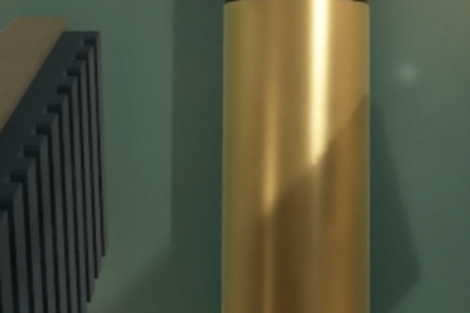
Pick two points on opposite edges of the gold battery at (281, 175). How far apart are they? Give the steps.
Actual span ≈ 1.4 cm
Endpoints: (223, 175), (369, 175)
Span in the image = 369 - 223 = 146 px
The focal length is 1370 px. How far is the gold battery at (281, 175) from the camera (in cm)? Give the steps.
Depth = focal length * actual span / span in the image = 1370 * 1.4 / 146 = 13.1 cm
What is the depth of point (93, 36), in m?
0.11
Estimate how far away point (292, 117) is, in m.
0.12
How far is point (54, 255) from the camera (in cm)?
9.1
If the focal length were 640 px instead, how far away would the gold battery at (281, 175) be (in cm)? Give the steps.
Depth = focal length * actual span / span in the image = 640 * 1.4 / 146 = 6.1 cm
